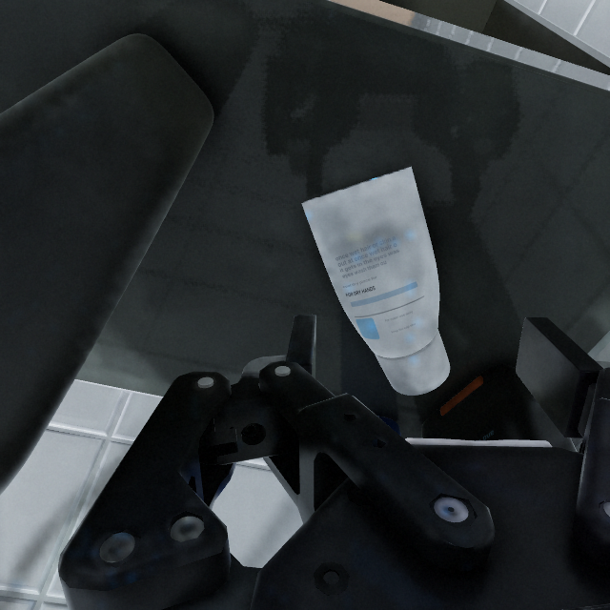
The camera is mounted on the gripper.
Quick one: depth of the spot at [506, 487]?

about 8.5 centimetres

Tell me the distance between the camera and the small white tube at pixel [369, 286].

about 19.3 centimetres

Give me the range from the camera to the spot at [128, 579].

about 6.7 centimetres

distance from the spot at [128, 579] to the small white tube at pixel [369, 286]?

about 14.3 centimetres

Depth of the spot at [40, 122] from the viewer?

about 9.2 centimetres

